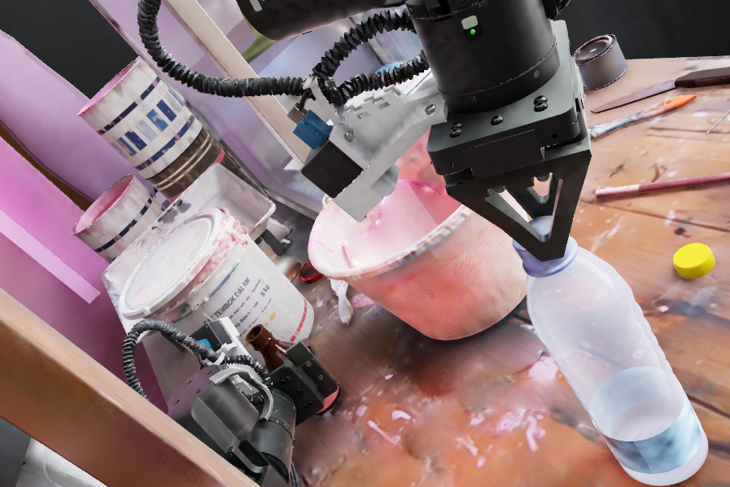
What's the grasp width for the water bottle @ (570, 300)?
[A] 9.2 cm
[B] 6.0 cm
B
Judging from the image, how far is the long thin rod @ (656, 186) from the water bottle @ (570, 300)?
[A] 93.1 cm
[B] 36.6 cm
[C] 58.4 cm
[D] 148.5 cm
B
What's the camera depth reading for the paintbrush @ (664, 108)?
[A] 73.4 cm
[B] 26.9 cm
[C] 44.4 cm
[D] 16.3 cm
A
